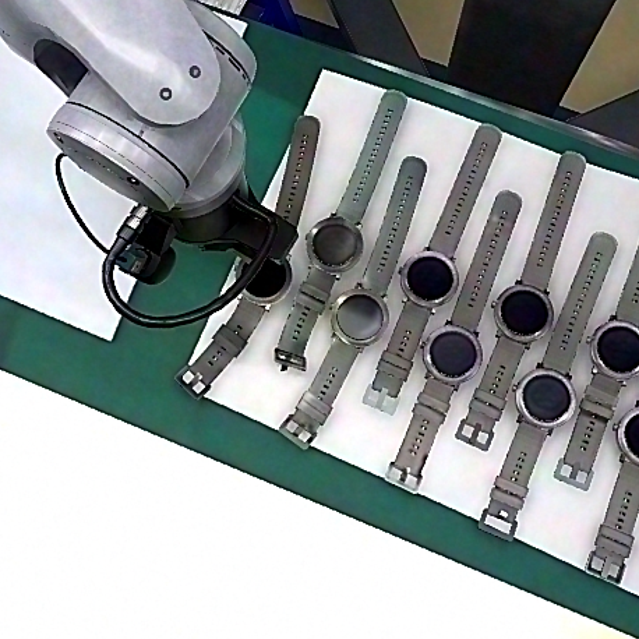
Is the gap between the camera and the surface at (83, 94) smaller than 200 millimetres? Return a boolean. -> False
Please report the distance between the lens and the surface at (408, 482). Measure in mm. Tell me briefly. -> Approximately 796 millimetres.
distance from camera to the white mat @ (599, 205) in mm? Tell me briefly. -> I'd estimate 836 millimetres.
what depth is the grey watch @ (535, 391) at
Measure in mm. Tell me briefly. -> Around 793 millimetres.
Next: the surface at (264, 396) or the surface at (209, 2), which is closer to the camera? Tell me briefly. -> The surface at (264, 396) is closer to the camera.
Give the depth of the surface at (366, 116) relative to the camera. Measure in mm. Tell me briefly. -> 854 millimetres or so.
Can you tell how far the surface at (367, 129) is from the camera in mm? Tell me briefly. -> About 852 millimetres from the camera.
